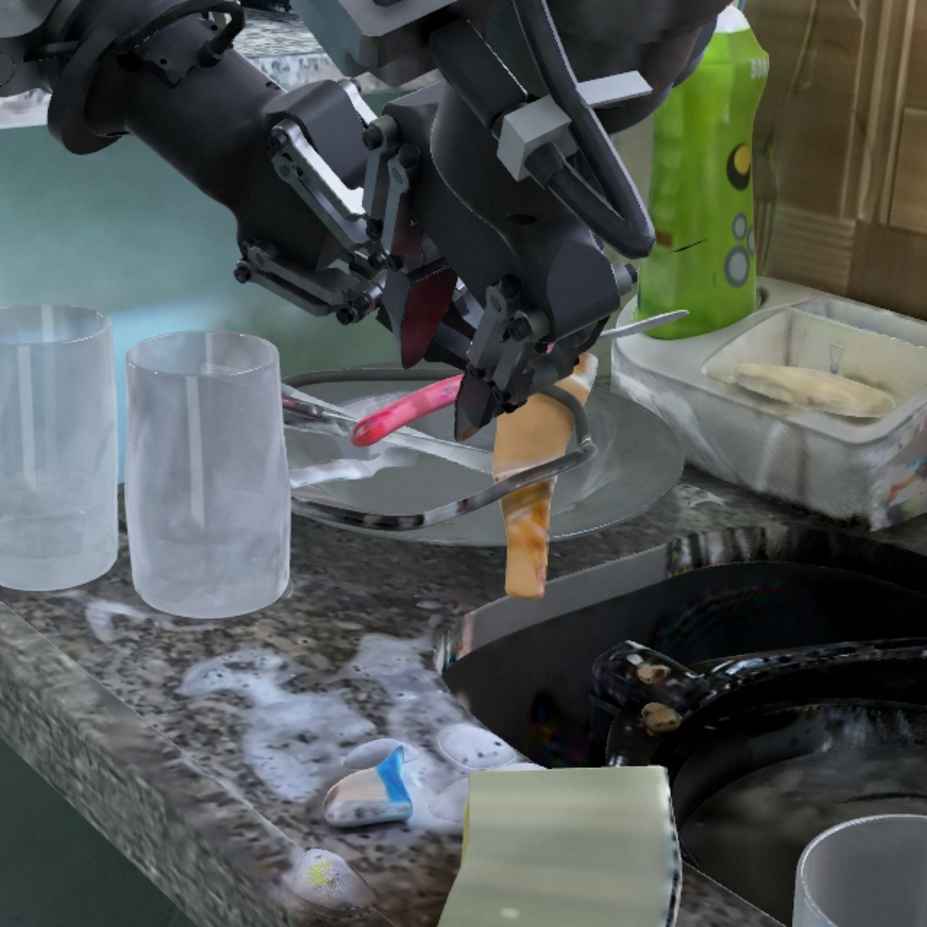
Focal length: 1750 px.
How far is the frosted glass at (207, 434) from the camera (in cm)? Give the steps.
Actual size: about 12.9 cm
Endpoints: (207, 330), (207, 618)
Size in pixels = 618 - 330 = 288 px
Depth = focal length * actual size / size in pixels = 1750 * 12.9 / 288 = 78.4 cm
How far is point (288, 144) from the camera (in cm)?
60.6
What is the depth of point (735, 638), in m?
0.905
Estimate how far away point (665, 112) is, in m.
0.949
